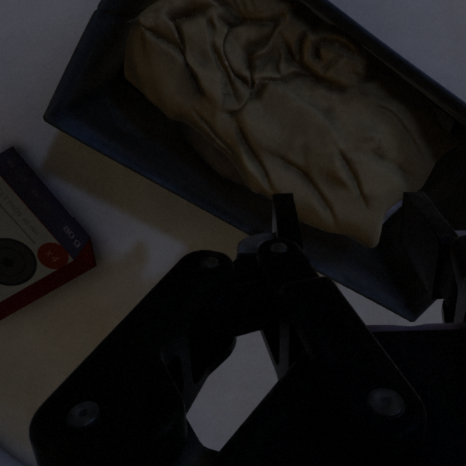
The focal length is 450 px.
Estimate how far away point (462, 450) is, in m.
0.070
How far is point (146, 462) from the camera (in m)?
0.071
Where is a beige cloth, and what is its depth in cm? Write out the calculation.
Location: (358, 128)
Opposite edges: (225, 154), (330, 23)
Size in the image = sqrt((330 - 225)^2 + (154 - 23)^2) = 168 px
Actual size: about 10.1 cm
Depth = focal length * actual size / size in the image = 450 * 10.1 / 168 = 27.1 cm
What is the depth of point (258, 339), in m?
0.490
